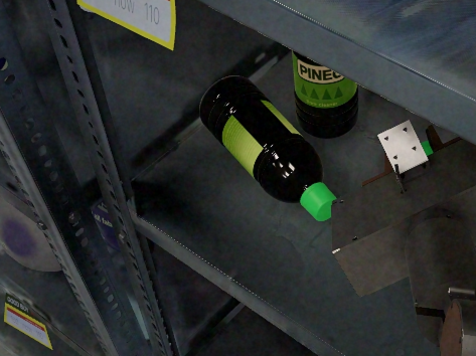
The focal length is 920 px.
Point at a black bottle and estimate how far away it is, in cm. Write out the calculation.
Pixel: (279, 168)
Endpoints: (238, 160), (284, 117)
Span in the image = sqrt((284 - 238)^2 + (160 - 117)^2) = 63 px
Physical span ≈ 6.4 cm
Distance = focal length * physical span / span in the image = 920 * 6.4 / 63 = 93.5 cm
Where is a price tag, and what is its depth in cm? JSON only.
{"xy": [29, 324], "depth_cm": 134.3}
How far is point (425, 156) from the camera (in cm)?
70.3
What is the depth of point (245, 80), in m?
0.965
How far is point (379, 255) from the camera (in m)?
0.657
